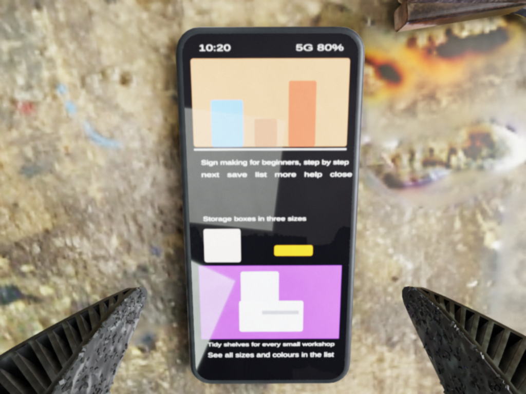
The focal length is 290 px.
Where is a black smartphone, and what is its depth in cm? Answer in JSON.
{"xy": [301, 145], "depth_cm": 12.8}
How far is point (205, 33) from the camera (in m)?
0.121
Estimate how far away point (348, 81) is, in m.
0.124
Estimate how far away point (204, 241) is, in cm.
13.5
